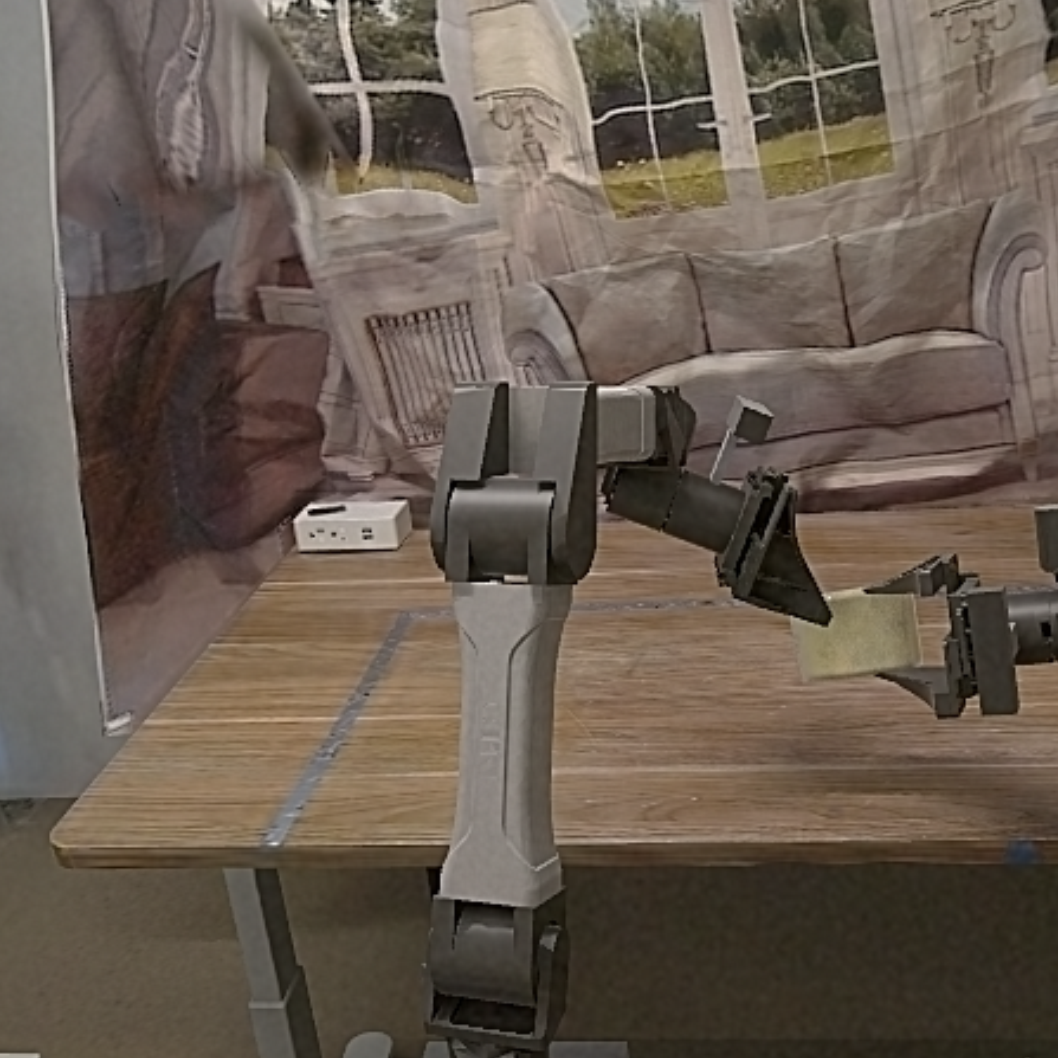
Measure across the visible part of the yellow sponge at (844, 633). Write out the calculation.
Actual size ≈ 10.5 cm
Opposite edges: (793, 641), (918, 624)
Size in the image = √((918 − 793)² + (641 − 624)²) = 126 px
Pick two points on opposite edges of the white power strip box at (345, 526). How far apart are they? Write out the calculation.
Actual size ≈ 15.5 cm
Opposite edges: (294, 528), (411, 525)
Size in the image = √((411 − 294)² + (528 − 525)²) = 117 px
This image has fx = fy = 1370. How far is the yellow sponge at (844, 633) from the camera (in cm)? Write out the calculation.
Distance from the camera = focal length × actual size ÷ size in the image = 1370 × 10.5 ÷ 126 = 114.2 cm
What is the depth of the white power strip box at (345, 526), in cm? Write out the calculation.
Distance from the camera = focal length × actual size ÷ size in the image = 1370 × 15.5 ÷ 117 = 181.5 cm
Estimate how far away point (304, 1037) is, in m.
1.780
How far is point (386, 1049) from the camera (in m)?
2.136
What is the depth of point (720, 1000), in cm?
222.0
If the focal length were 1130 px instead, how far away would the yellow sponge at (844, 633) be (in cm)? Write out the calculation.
Distance from the camera = focal length × actual size ÷ size in the image = 1130 × 10.5 ÷ 126 = 94.2 cm
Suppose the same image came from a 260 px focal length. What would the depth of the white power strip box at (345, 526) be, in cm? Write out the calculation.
Distance from the camera = focal length × actual size ÷ size in the image = 260 × 15.5 ÷ 117 = 34.4 cm
